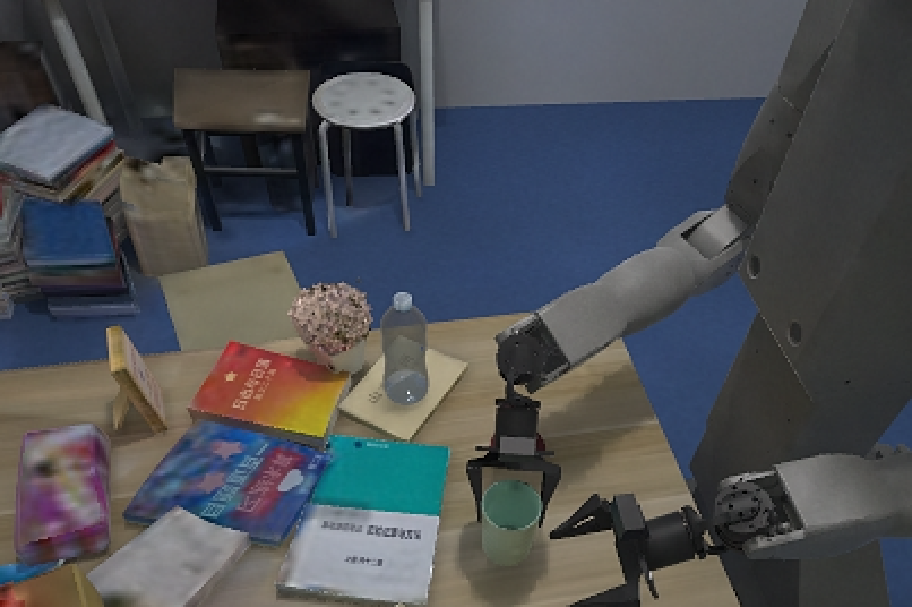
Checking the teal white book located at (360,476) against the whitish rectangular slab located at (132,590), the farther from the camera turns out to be the teal white book.
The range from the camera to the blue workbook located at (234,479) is 1.124 meters.
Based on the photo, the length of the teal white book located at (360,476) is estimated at 0.184 meters.
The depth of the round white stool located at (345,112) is 2.311 meters.
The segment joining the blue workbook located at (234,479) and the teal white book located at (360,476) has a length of 0.186 meters.
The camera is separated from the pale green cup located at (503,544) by 0.998 meters.
